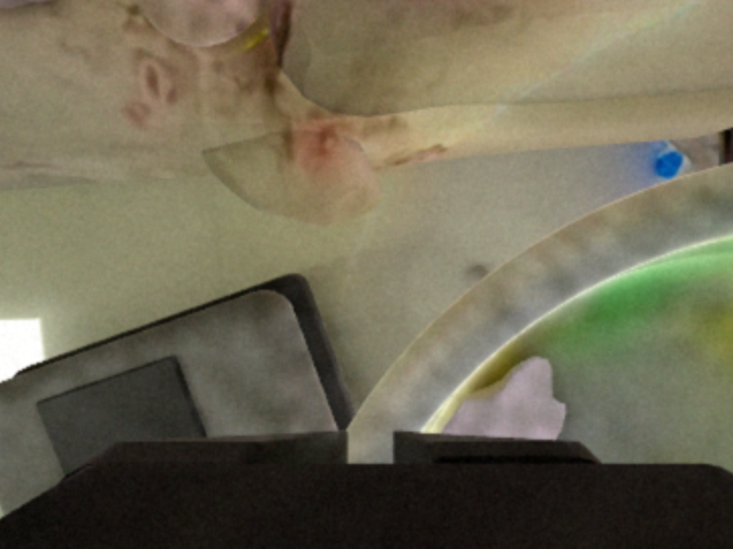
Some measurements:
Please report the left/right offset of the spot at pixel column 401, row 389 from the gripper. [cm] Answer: right 1.0
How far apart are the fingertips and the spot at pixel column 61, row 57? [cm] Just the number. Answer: 33.1
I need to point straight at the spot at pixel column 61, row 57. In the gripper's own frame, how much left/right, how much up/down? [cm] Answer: left 21.3, up 18.6
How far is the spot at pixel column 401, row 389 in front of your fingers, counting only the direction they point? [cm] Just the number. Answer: 5.3
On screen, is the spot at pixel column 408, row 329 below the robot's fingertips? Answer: no
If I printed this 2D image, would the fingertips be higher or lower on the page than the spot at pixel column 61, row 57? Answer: lower
